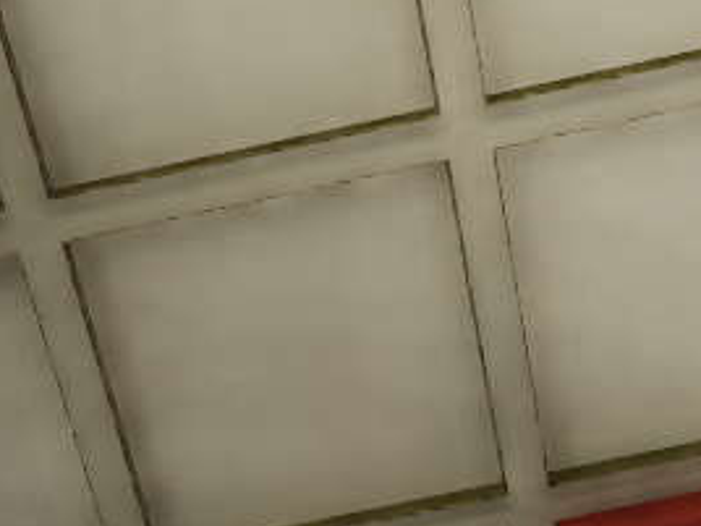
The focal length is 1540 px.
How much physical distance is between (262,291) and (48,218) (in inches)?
0.62

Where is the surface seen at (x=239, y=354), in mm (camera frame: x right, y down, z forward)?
(-8, 7, 110)

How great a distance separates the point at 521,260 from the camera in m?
0.109

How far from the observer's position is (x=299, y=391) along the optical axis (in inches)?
4.37

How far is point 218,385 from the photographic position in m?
0.110

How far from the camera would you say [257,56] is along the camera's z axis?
10.2 centimetres

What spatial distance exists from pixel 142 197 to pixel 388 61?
0.061ft

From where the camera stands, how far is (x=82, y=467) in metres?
0.112

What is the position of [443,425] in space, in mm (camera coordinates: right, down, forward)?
(7, 12, 113)

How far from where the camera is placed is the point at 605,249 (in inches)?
4.29

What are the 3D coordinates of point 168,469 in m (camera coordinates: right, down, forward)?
(-0.013, 0.015, 0.112)

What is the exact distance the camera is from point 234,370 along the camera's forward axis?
0.110 meters

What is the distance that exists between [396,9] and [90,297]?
0.095 feet

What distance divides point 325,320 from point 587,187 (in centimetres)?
2.0

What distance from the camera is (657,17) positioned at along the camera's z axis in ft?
0.338

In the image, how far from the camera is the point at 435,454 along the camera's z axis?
11.4 cm
